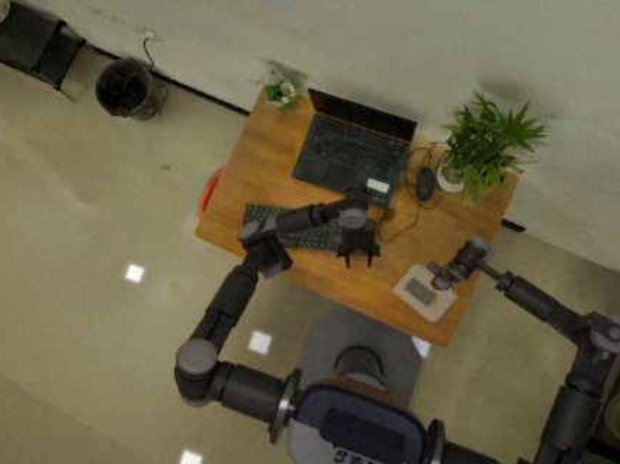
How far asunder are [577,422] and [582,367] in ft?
0.387

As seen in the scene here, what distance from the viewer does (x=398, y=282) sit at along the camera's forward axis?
173.2cm

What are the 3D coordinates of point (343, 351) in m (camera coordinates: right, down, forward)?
(0.145, 0.523, 2.406)

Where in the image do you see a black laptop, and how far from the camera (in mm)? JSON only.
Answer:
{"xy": [324, 145], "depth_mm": 1826}

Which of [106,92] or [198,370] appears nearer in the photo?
[198,370]

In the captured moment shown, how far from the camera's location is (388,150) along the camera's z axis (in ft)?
5.908

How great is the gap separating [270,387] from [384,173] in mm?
855

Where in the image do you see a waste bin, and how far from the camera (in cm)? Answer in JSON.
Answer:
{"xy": [116, 96], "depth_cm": 242.3}

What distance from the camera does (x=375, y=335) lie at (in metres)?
2.414

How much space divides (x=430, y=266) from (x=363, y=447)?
0.694m

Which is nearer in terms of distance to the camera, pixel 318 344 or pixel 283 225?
pixel 283 225

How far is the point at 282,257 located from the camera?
1468mm

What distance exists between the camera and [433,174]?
1787 millimetres

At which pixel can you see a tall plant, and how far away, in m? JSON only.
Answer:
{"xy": [450, 179], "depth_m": 1.692}

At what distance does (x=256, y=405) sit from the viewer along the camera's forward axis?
3.960 feet

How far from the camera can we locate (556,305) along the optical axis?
1265 mm

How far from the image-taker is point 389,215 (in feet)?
5.882

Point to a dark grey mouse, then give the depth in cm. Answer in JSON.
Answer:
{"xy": [426, 184], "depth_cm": 177.3}

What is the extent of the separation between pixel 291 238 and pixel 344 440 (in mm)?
908

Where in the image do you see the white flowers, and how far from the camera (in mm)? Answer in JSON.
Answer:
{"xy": [278, 86], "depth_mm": 1799}

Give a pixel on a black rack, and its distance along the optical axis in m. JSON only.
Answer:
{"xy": [35, 39], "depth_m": 2.370}

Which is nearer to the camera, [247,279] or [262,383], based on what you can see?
[262,383]

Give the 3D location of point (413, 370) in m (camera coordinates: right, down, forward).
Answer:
(0.443, 0.597, 2.380)
